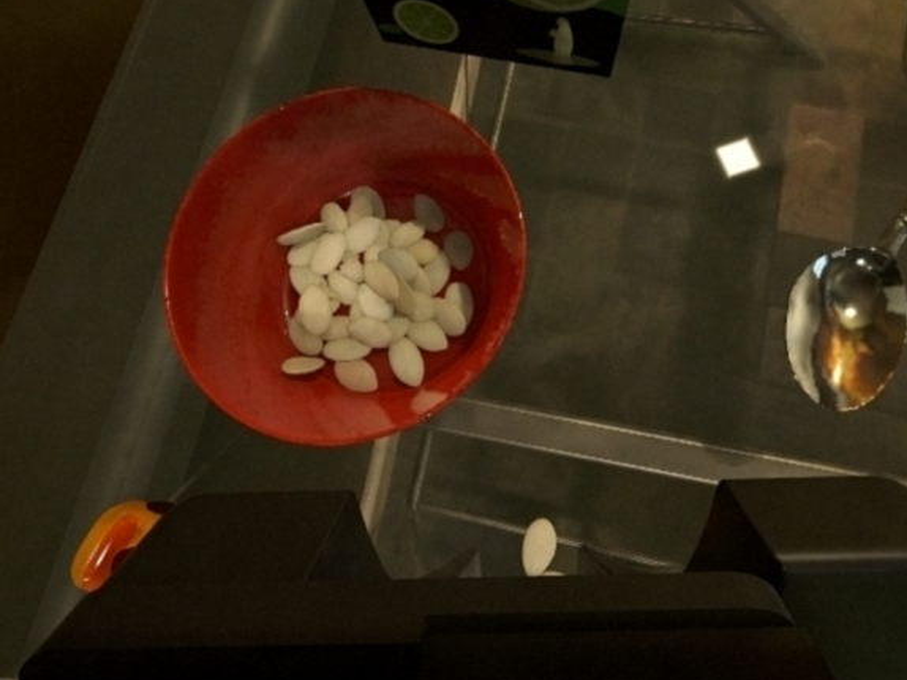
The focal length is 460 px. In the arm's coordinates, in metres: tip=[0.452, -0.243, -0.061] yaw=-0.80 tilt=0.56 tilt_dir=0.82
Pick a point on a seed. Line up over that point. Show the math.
Seed: pixel (542, 535)
Spot straight below the gripper: (529, 533)
Gap right in the image ≈ 0.004 m
Gap up in the image ≈ 0.000 m
Image right, in the arm's axes = (cos(yaw), sin(yaw)) = (cos(-0.80), sin(-0.80)) = (0.697, -0.717)
Image up, in the arm's axes = (-sin(yaw), cos(yaw)) = (0.717, 0.697)
Move = gap right · image right + gap up · image up = 0.004 · (0.697, -0.717) + 0.000 · (0.717, 0.697) = (0.003, -0.003) m
Target = tip + move = (0.452, -0.243) + (0.003, -0.003) = (0.455, -0.246) m
Distance to move = √(0.003² + (-0.003)²) = 0.004 m
Already lined up (within 0.02 m)? 0.004 < 0.02, so yes
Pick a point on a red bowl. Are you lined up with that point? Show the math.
Red bowl: pixel (321, 162)
Spot straight below the gripper: (529, 533)
Gap right in the image ≈ -0.078 m
Gap up in the image ≈ 0.142 m
Image right, in the arm's axes = (cos(yaw), sin(yaw)) = (cos(-0.80), sin(-0.80)) = (0.697, -0.717)
Image up, in the arm's axes = (-sin(yaw), cos(yaw)) = (0.717, 0.697)
Move = gap right · image right + gap up · image up = -0.078 · (0.697, -0.717) + 0.142 · (0.717, 0.697) = (0.047, 0.155) m
Target = tip + move = (0.452, -0.243) + (0.047, 0.155) = (0.499, -0.088) m
Distance to move = √(0.047² + 0.155²) = 0.162 m
Lined up (within 0.02 m)? 0.162 ≥ 0.02, so no
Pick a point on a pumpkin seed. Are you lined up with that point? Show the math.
Pumpkin seed: pixel (310, 317)
Spot straight below the gripper: (529, 533)
Gap right in the image ≈ -0.085 m
Gap up in the image ≈ 0.082 m
Image right, in the arm's axes = (cos(yaw), sin(yaw)) = (cos(-0.80), sin(-0.80)) = (0.697, -0.717)
Image up, in the arm's axes = (-sin(yaw), cos(yaw)) = (0.717, 0.697)
Move = gap right · image right + gap up · image up = -0.085 · (0.697, -0.717) + 0.082 · (0.717, 0.697) = (0.000, 0.118) m
Target = tip + move = (0.452, -0.243) + (0.000, 0.118) = (0.452, -0.125) m
Distance to move = √(0.000² + 0.118²) = 0.118 m
Lined up (within 0.02 m)? 0.118 ≥ 0.02, so no
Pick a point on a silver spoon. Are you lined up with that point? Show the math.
Silver spoon: pixel (838, 315)
Spot straight below the gripper: (529, 533)
Gap right in the image ≈ 0.123 m
Gap up in the image ≈ 0.076 m
Image right, in the arm's axes = (cos(yaw), sin(yaw)) = (cos(-0.80), sin(-0.80)) = (0.697, -0.717)
Image up, in the arm's axes = (-sin(yaw), cos(yaw)) = (0.717, 0.697)
Move = gap right · image right + gap up · image up = 0.123 · (0.697, -0.717) + 0.076 · (0.717, 0.697) = (0.140, -0.035) m
Target = tip + move = (0.452, -0.243) + (0.140, -0.035) = (0.592, -0.278) m
Distance to move = √(0.140² + (-0.035)²) = 0.144 m
Lined up (within 0.02 m)? 0.144 ≥ 0.02, so no
